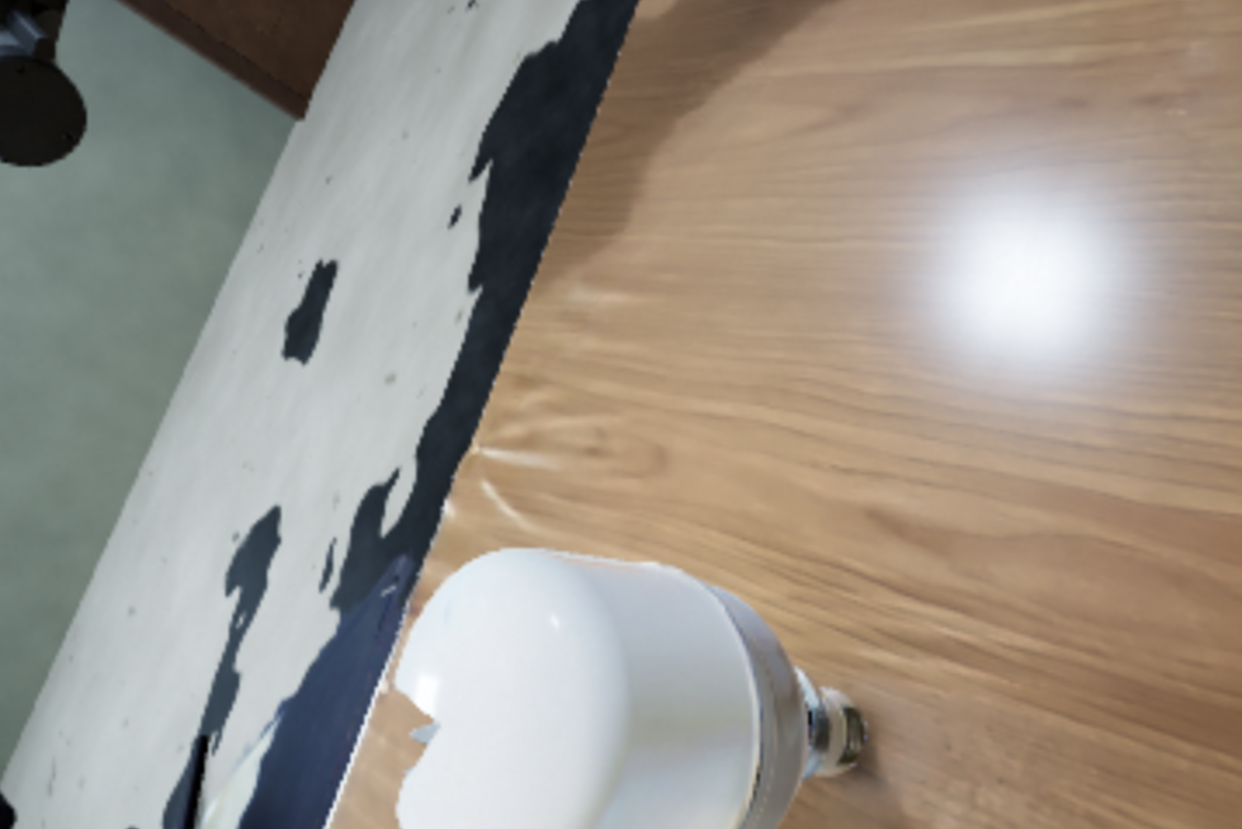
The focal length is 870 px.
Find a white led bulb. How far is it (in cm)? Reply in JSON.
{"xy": [619, 709], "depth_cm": 19.7}
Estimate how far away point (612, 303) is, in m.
0.491
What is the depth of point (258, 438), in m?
2.324
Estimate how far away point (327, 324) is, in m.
2.272
